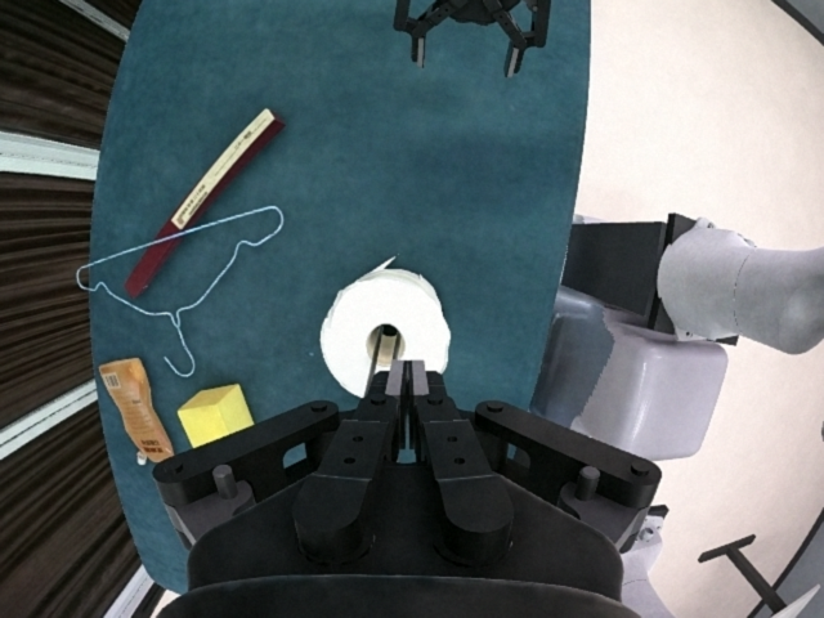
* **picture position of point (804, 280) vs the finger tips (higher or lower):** higher
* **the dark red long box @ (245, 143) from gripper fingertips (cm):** 39.3
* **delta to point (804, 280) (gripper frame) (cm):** right: 36.3, up: 4.6, forward: 6.8
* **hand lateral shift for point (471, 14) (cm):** right: 5.7
